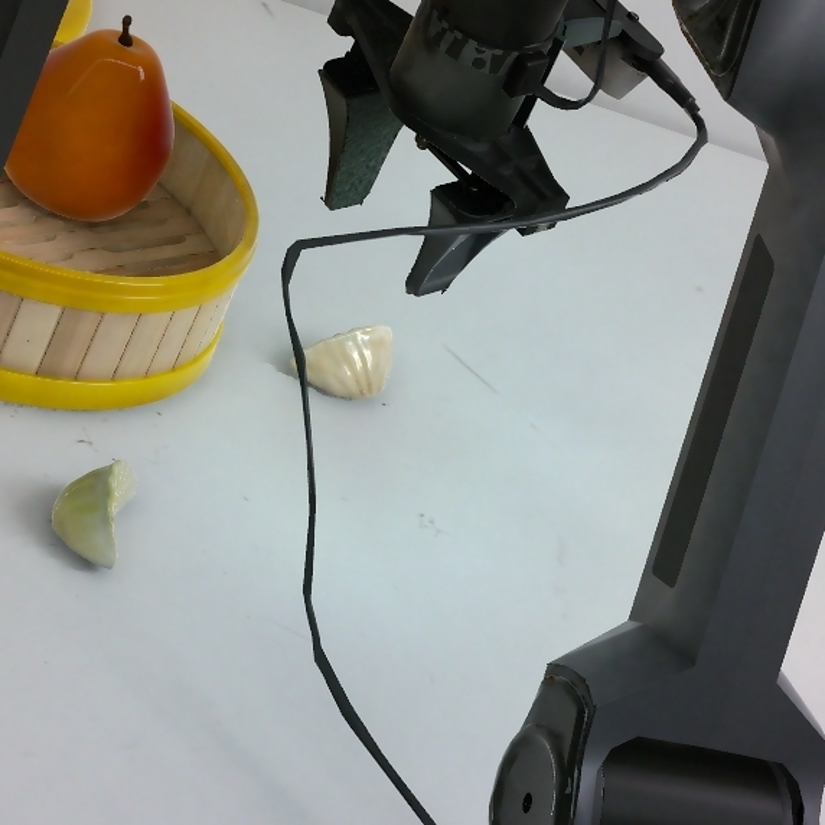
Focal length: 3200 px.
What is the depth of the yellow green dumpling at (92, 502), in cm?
133.6
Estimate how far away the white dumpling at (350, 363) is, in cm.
148.4
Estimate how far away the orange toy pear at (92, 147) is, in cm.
142.6
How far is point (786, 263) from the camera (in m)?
1.003
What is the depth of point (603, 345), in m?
1.611
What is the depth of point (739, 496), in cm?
100.9
